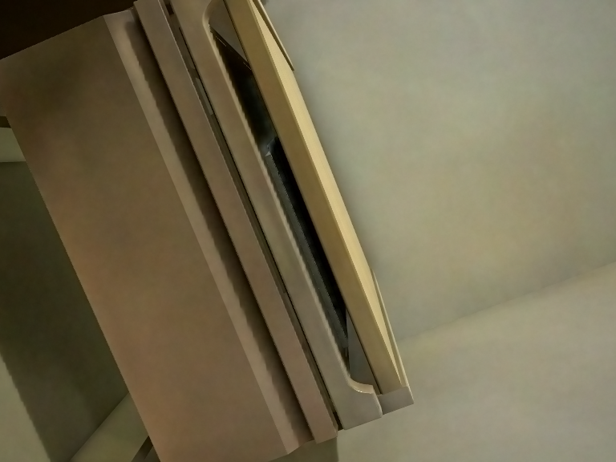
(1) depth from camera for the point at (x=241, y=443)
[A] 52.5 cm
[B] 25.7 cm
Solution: [A]
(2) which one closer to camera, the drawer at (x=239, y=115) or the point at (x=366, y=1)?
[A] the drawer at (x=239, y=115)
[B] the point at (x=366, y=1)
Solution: [A]
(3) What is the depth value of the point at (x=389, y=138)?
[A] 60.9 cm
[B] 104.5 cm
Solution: [B]
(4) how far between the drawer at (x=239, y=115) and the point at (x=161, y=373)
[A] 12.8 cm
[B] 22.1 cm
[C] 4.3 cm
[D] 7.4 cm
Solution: [B]
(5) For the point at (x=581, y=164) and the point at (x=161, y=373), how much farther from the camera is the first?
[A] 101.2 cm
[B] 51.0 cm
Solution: [B]
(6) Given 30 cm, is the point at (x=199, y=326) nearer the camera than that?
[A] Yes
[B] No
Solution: [B]
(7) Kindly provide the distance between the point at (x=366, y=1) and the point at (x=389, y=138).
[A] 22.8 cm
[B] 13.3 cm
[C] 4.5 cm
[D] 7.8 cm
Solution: [A]
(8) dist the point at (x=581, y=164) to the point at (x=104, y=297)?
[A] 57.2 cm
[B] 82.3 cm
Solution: [B]
